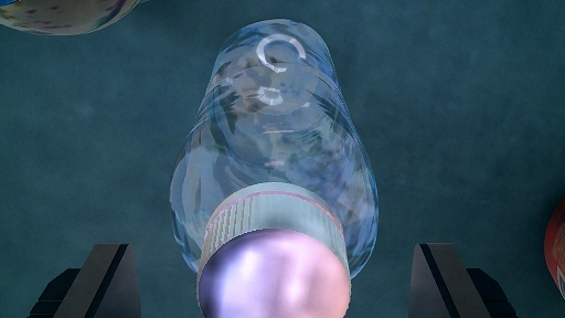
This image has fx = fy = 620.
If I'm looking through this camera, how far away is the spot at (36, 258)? About 324 millimeters
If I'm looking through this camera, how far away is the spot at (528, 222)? About 318 millimeters
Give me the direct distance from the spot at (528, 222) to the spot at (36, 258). About 255 millimeters
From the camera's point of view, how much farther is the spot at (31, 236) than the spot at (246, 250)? About 199 millimeters
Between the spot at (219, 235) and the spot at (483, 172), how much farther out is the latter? About 183 millimeters
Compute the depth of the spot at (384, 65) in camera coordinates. About 287 millimeters
